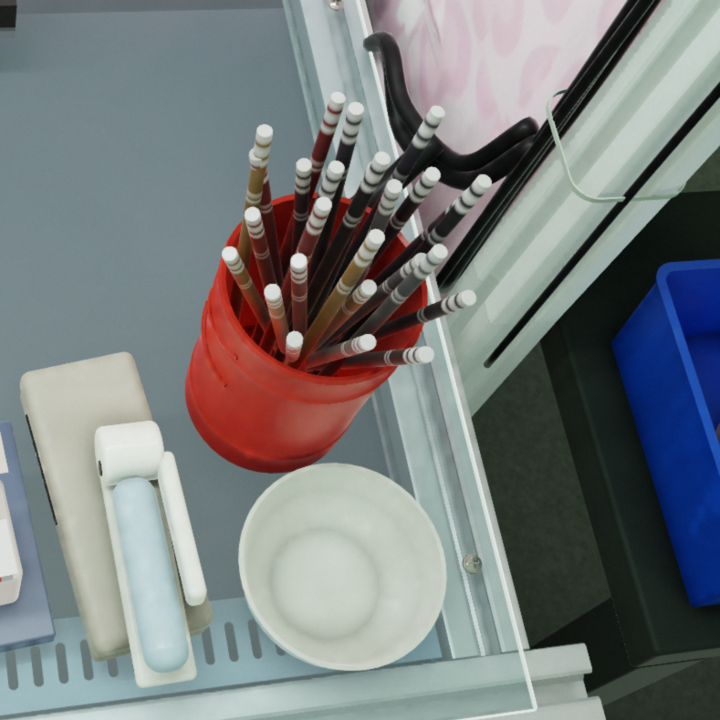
Can you estimate how wide the white bowl at (348, 587) actually is? Use a full sentence. -> The real width of the white bowl at (348, 587) is roughly 9.2 cm.
Find the distance between the pencil at (301, 276) and the pencils at (314, 235). Use a full sentence. -> Measured in 3D, the distance from the pencil at (301, 276) to the pencils at (314, 235) is 2.3 cm.
What is the distance between the camera and the white bowl at (348, 587)? Use a full sentence. -> From the lens, the white bowl at (348, 587) is about 64.2 cm away.
